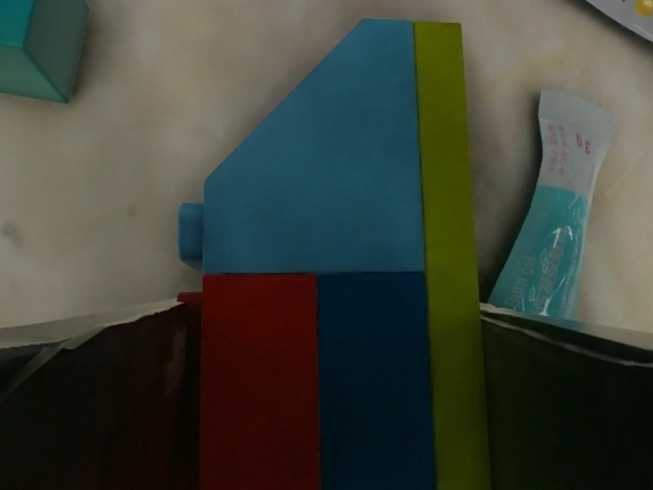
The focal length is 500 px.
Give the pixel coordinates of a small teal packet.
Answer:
(583, 146)

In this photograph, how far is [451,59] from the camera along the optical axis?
0.094 metres

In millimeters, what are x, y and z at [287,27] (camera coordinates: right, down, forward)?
(-10, -55, 126)

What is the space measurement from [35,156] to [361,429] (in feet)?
0.302

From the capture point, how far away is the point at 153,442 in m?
0.070

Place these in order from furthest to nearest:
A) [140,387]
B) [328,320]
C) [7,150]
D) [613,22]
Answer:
[613,22] → [7,150] → [328,320] → [140,387]

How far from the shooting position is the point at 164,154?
4.57 inches

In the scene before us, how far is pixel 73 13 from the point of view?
108 mm

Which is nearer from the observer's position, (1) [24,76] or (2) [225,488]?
(2) [225,488]

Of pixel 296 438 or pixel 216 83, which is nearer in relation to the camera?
pixel 296 438

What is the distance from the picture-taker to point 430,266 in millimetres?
88

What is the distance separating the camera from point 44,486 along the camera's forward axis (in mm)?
43

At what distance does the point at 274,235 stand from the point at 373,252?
1.7 cm

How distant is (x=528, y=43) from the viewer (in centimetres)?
13.7

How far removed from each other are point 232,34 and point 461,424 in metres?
0.102

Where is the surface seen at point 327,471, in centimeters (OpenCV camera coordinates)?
(0.0, 3.7, 8.1)

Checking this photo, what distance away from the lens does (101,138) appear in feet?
0.375

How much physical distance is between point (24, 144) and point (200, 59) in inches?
1.77
